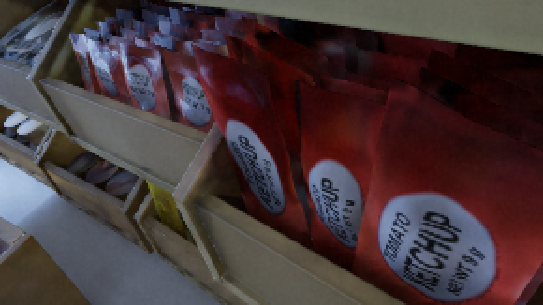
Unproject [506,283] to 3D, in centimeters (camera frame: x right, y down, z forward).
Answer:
(5.2, 3.0, 11.5)

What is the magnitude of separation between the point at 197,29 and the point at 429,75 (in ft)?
0.53

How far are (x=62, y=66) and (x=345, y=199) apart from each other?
8.79 inches

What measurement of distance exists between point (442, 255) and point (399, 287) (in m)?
0.02

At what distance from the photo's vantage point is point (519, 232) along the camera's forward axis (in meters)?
0.11

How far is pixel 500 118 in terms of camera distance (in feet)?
0.35

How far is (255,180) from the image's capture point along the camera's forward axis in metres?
0.17

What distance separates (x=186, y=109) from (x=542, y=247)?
0.16 metres

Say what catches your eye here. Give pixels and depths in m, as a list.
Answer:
- ketchup sachet (263, 165): 0.161 m

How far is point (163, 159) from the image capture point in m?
0.23

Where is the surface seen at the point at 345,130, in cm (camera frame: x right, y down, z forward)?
(1.9, -0.5, 13.1)

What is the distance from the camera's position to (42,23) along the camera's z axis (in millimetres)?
387

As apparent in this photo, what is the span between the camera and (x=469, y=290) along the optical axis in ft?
0.41

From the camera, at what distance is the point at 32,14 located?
1.399ft

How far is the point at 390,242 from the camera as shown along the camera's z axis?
129 millimetres
